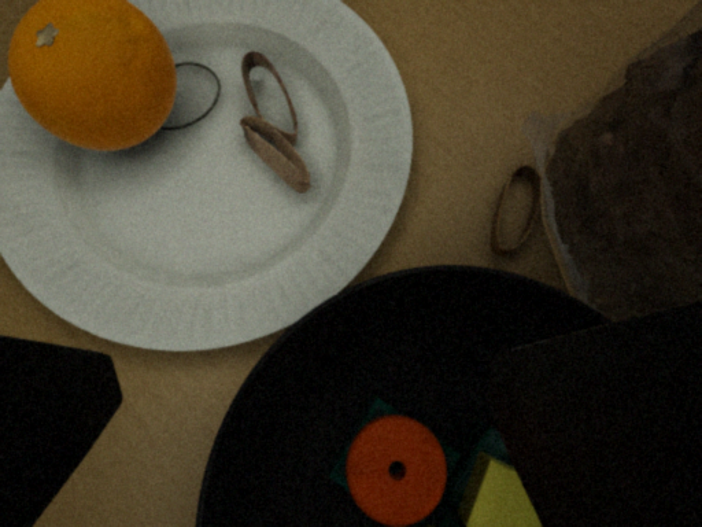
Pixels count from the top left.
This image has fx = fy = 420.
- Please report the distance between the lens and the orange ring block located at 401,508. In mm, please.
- 156 mm.
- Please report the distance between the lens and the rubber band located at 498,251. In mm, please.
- 223 mm.
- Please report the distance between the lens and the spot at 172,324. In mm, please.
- 201 mm.
